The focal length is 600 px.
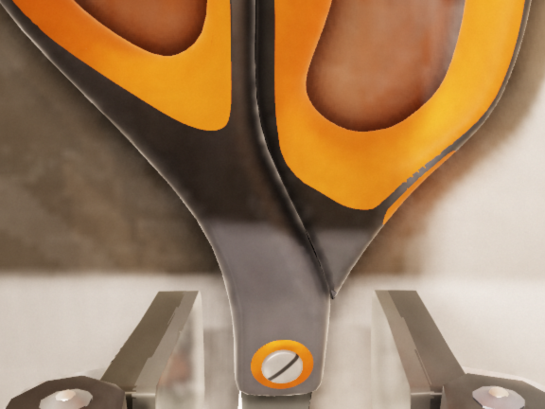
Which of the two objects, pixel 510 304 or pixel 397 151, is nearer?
pixel 397 151

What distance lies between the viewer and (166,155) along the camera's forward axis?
89 mm

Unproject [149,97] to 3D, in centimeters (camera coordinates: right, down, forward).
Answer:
(-1.7, -1.5, 8.5)

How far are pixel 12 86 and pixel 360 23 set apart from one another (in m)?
0.057

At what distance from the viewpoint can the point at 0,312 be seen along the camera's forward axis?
0.400ft

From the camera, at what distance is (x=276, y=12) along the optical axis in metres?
0.078

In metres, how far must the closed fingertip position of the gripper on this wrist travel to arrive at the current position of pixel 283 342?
0.002

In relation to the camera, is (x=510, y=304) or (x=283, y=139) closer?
(x=283, y=139)

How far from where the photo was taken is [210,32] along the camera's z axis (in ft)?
0.269

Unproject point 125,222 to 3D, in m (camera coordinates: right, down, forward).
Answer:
(-0.027, 0.003, 0.111)

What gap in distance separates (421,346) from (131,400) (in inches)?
1.46

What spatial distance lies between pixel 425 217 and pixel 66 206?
0.065m

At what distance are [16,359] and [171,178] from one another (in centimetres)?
6.4

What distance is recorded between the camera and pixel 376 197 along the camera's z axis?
0.094 m

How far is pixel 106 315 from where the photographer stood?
0.121 m

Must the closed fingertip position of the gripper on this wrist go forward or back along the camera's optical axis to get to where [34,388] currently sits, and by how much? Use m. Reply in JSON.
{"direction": "back", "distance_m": 0.043}

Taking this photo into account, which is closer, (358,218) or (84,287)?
(358,218)

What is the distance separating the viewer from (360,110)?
0.326 feet

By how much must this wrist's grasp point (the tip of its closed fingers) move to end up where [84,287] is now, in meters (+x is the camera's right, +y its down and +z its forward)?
(-0.040, -0.009, 0.012)

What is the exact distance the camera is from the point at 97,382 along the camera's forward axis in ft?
0.212

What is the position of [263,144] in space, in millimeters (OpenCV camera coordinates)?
(-1, -10, 95)

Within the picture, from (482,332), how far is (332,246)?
44mm

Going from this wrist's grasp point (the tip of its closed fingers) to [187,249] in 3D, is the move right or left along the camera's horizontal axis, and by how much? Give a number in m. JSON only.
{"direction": "left", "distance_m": 0.019}

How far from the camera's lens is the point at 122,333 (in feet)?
0.405

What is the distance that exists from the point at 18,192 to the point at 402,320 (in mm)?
71
